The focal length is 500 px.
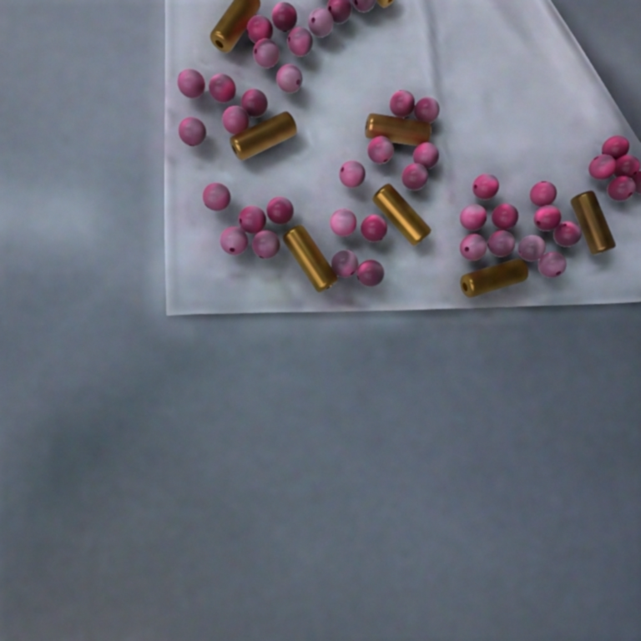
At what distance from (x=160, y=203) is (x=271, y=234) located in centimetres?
3.5

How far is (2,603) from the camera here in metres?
0.12

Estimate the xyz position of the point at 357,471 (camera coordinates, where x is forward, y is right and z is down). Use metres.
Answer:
(0.140, 0.010, 0.043)

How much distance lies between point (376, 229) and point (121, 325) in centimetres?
7.6

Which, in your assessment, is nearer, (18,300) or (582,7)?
(18,300)

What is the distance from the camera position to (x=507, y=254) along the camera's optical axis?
149mm

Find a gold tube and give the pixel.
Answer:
(396, 204)

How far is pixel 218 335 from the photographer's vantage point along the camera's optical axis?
0.464 feet

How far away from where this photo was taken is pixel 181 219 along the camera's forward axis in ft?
0.47

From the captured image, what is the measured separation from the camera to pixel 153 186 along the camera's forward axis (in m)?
0.15

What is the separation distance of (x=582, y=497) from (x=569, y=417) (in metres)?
0.02

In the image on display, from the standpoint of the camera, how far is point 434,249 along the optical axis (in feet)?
0.50

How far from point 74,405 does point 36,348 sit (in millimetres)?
19

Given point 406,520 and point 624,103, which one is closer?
point 406,520

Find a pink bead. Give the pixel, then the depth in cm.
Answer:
[610,148], 16.0 cm

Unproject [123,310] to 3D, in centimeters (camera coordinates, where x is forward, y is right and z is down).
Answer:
(13.9, -5.5, -0.3)

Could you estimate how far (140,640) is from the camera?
0.413 feet

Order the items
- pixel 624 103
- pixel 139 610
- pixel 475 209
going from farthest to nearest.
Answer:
pixel 624 103
pixel 475 209
pixel 139 610

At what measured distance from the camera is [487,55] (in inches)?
6.61
